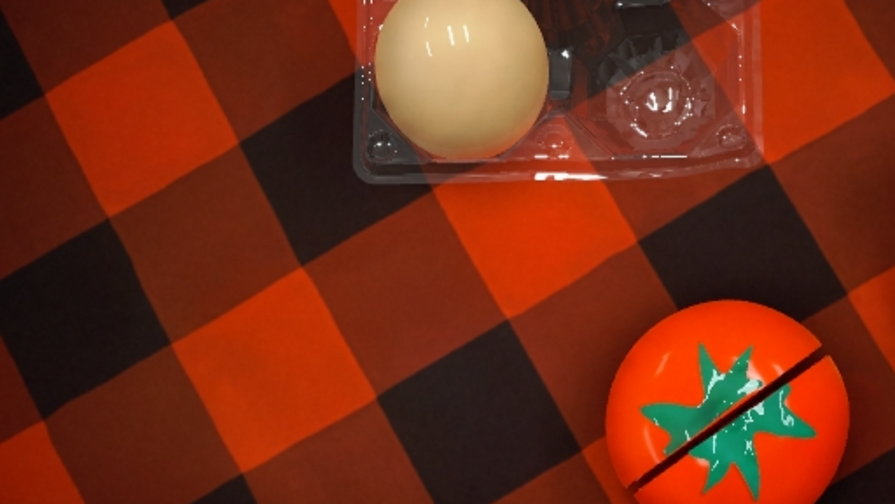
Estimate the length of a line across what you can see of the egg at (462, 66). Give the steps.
True span ≈ 4.4 cm
Endpoints: (374, 66), (548, 66)
Span in the image = 548 - 374 = 174 px
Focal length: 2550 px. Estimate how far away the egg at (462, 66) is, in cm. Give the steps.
Distance = focal length × true span / span in the image = 2550 × 4.4 / 174 = 64.5 cm
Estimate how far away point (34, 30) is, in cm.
71.0
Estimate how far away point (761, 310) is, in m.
0.633
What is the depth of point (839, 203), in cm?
67.8
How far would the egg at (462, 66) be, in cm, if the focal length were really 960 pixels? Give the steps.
Distance = focal length × true span / span in the image = 960 × 4.4 / 174 = 24.3 cm
